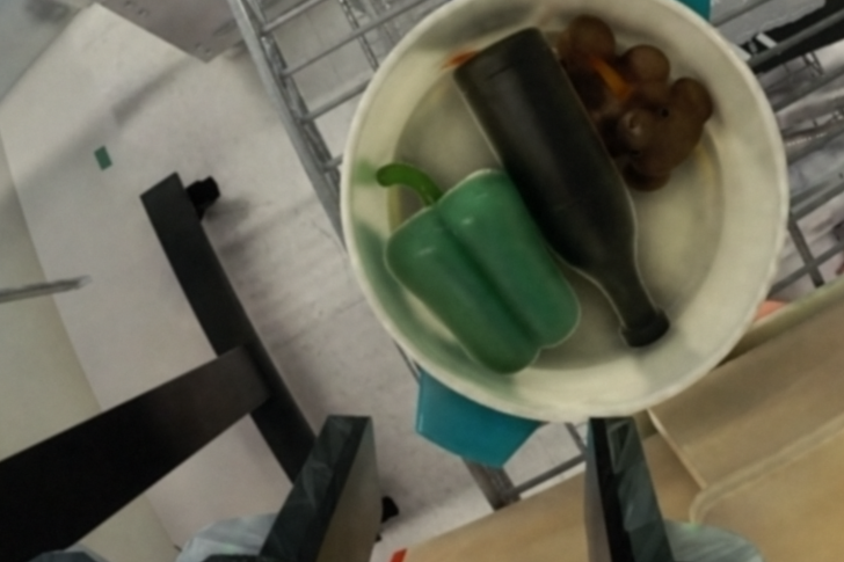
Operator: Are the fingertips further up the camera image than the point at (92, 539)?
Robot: Yes.
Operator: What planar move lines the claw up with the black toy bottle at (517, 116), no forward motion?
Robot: The move is 6 mm right and 49 mm up.
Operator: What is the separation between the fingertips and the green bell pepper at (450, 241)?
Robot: Around 90 mm, I'd say.
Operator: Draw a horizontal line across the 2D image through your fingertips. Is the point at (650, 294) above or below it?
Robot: In the 2D image, the point at (650, 294) is above the fingertips.
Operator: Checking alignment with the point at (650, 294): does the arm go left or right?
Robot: That's right.
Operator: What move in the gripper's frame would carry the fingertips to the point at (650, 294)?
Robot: The fingertips will meet the point at (650, 294) after a gripper-frame move of 53 mm right, 15 mm down and 126 mm forward.
